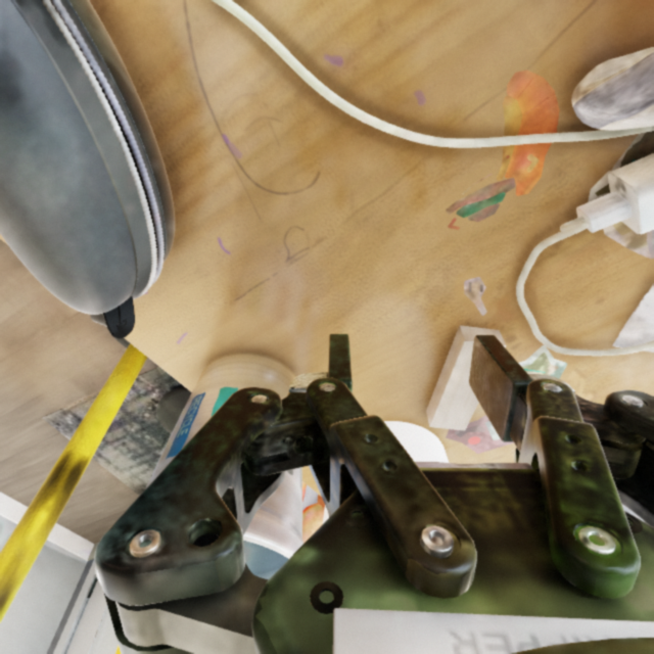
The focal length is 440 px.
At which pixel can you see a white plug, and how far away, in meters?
(608, 215), 0.196 meters

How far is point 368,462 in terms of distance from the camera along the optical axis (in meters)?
0.087

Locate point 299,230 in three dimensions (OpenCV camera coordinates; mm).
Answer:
(-14, -50, 226)

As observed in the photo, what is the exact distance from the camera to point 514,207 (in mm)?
216

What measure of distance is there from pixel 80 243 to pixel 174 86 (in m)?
0.082

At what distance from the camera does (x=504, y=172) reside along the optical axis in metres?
0.206

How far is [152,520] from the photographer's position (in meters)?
0.079

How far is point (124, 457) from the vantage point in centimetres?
186.8

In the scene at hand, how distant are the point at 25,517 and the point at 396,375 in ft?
3.104

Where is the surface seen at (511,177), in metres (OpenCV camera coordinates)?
(0.087, -0.070, 0.207)

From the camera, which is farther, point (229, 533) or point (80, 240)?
point (80, 240)

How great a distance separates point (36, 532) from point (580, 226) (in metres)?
1.055

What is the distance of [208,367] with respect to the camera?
276 millimetres

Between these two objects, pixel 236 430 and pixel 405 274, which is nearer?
pixel 236 430

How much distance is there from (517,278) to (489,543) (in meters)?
0.191

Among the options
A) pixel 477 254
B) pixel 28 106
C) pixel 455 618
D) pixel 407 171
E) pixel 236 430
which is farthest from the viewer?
pixel 477 254

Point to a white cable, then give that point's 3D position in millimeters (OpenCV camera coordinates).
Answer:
(570, 136), at (106, -83, 191)

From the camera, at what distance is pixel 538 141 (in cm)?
19.4

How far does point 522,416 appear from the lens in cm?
12.6
